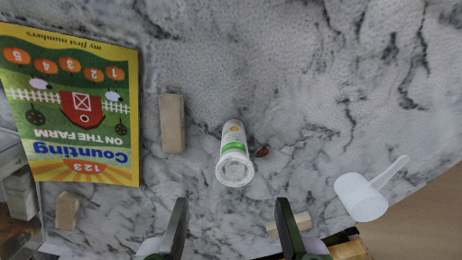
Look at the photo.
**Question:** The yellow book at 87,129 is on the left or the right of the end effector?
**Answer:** left

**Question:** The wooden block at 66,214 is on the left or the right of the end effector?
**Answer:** left

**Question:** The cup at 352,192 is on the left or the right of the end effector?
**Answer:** right

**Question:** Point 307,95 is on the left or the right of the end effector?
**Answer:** right

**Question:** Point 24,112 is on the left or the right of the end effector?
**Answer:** left

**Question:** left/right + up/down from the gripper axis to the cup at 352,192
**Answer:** 15.9 cm to the right, then 7.6 cm down

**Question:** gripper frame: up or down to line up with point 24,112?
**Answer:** up

